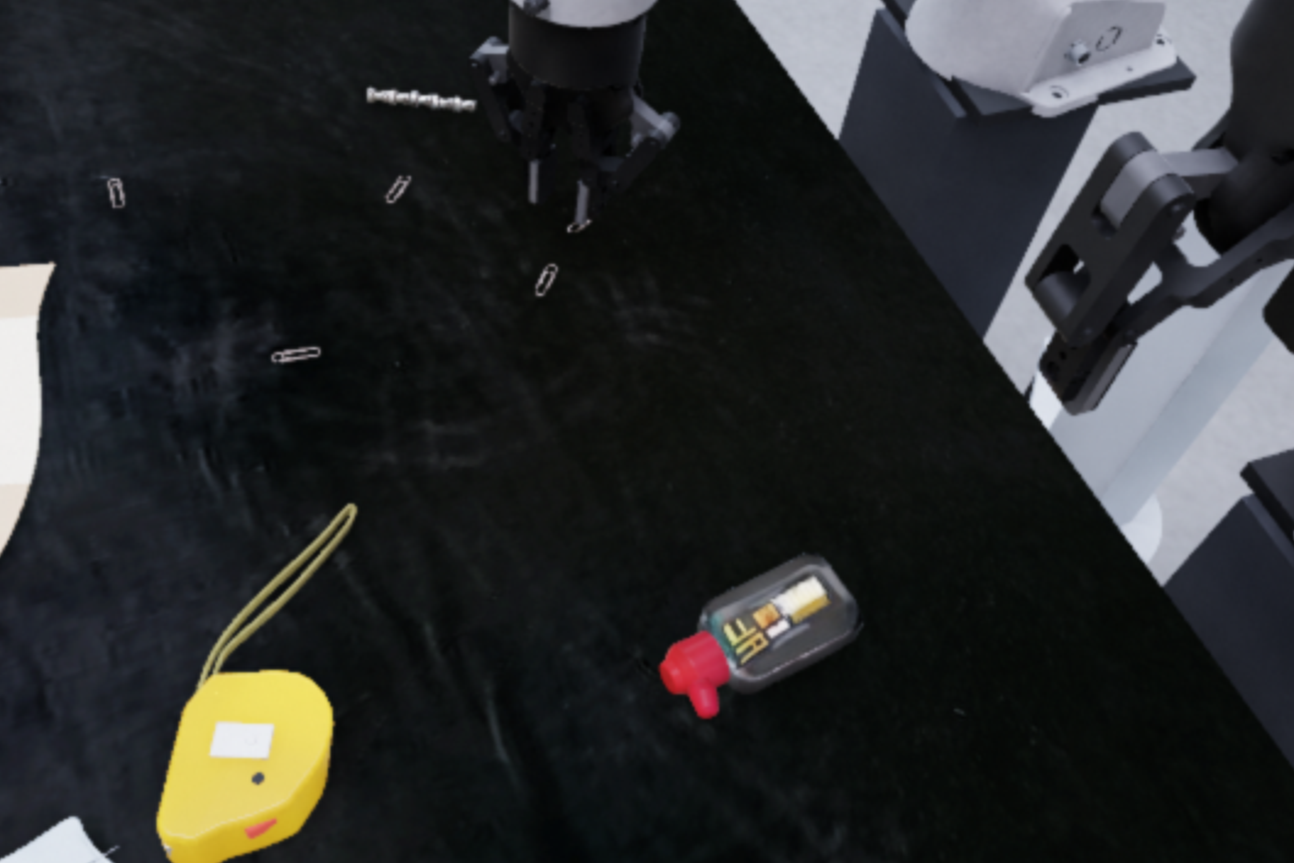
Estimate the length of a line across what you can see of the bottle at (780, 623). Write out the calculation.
True span ≈ 5.1 cm
Edges: (757, 576), (802, 667)
Apparent span = √((802 − 757)² + (667 − 576)²) = 102 px
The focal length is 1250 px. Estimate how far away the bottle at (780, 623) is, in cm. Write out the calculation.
Distance from the camera = focal length × true span ÷ apparent span = 1250 × 5.1 ÷ 102 = 62.5 cm
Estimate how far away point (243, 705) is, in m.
0.586
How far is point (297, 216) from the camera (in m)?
0.829
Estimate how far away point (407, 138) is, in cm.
88.7
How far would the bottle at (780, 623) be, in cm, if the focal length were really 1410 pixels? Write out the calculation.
Distance from the camera = focal length × true span ÷ apparent span = 1410 × 5.1 ÷ 102 = 70.5 cm
